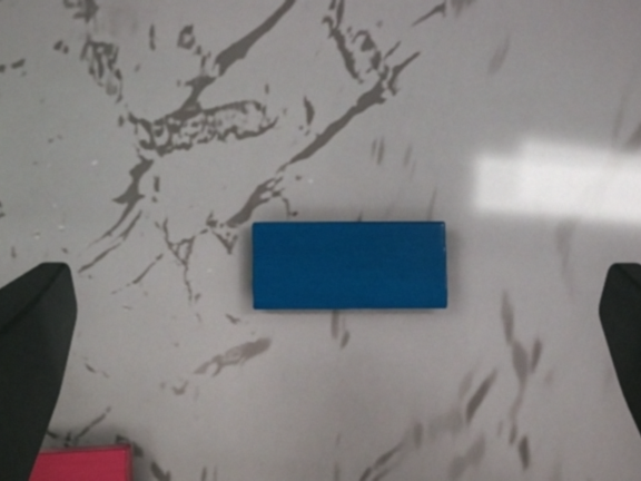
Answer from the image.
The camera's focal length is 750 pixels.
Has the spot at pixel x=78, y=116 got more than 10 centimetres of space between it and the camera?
yes
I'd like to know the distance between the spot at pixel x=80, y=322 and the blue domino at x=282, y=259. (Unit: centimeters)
~4.9 centimetres
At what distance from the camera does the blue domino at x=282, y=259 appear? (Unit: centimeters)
Roughly 16.7 centimetres from the viewpoint.
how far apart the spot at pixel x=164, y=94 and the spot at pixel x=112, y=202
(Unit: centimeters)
Close to 2.8 centimetres.
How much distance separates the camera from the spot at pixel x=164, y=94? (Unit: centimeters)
Depth: 17.6 centimetres.
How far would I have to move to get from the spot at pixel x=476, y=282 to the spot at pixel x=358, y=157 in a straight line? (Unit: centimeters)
Best guess: 4.0 centimetres.
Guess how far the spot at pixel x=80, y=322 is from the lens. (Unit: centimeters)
17.1 centimetres from the camera.
